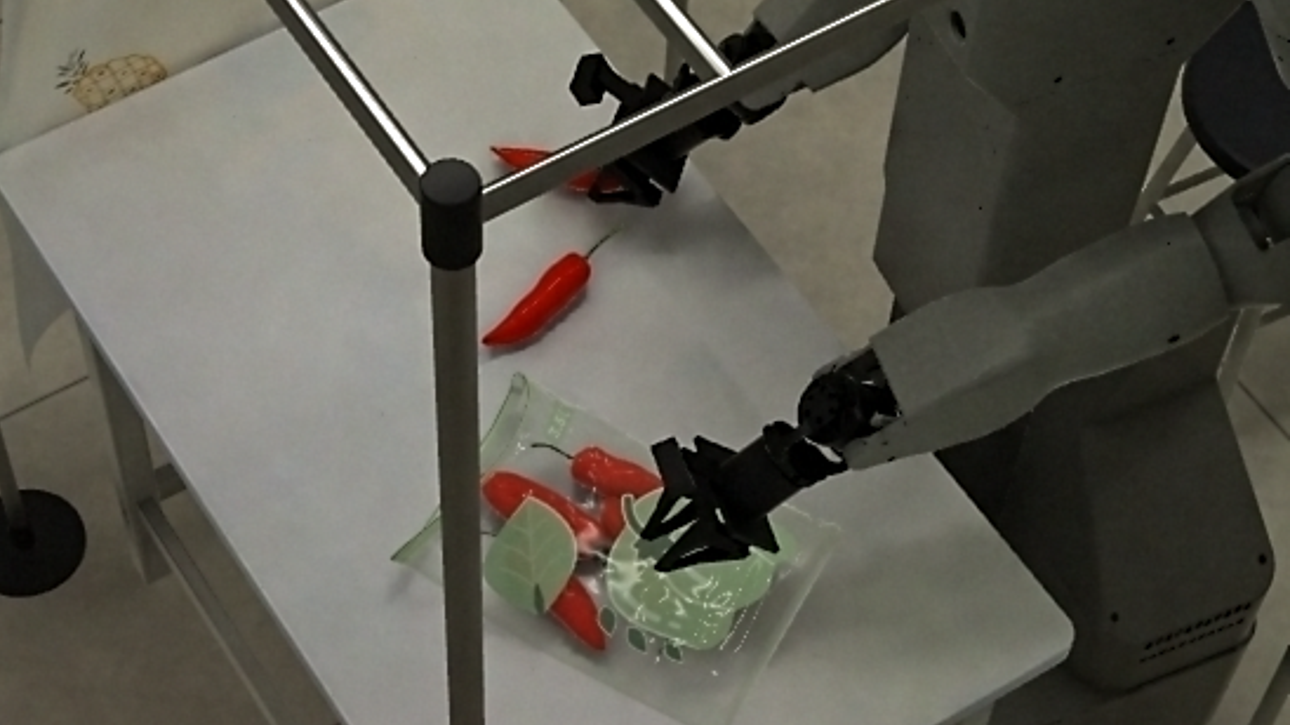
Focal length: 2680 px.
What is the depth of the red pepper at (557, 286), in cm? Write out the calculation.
Actual size ≈ 16.8 cm
Endpoints: (499, 345), (621, 223)
Apparent size = √((621 − 499)² + (345 − 223)²) = 173 px
Depth = focal length × actual size / apparent size = 2680 × 16.8 / 173 = 260.3 cm
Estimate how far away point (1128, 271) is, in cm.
214.9
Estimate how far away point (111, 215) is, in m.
2.609
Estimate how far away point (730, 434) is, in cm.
248.2
